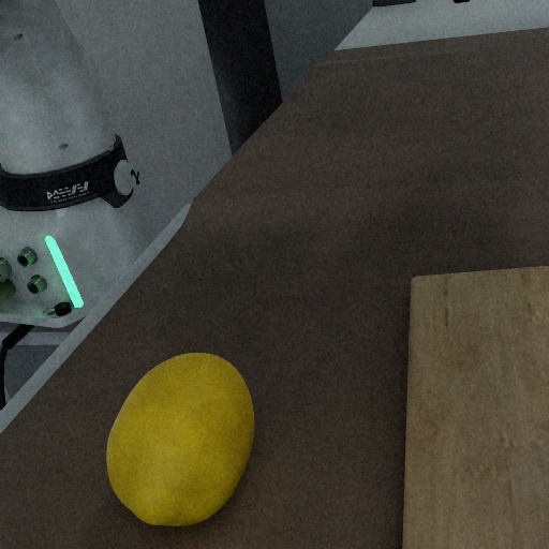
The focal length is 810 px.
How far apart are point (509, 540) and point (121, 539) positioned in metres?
0.17

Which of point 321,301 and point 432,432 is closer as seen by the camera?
point 432,432

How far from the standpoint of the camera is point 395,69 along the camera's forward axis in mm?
963

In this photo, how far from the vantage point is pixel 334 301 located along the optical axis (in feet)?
1.70

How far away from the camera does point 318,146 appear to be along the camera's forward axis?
0.78 metres

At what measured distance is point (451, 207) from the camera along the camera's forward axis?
1.995 feet

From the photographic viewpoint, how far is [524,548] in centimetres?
30.6

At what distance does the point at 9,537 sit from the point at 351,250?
0.983 feet

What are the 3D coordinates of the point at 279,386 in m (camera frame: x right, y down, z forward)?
(0.003, 0.062, 0.450)

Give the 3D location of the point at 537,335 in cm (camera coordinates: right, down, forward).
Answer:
(13.7, 3.2, 42.3)

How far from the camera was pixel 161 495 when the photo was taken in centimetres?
33.2

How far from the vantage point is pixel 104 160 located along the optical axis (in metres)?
0.75

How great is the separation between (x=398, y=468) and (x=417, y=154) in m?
0.39

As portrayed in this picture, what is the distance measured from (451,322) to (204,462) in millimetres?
176

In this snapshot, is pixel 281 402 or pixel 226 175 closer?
pixel 281 402

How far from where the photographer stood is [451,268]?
1.734ft

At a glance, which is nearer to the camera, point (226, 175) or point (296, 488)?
point (296, 488)

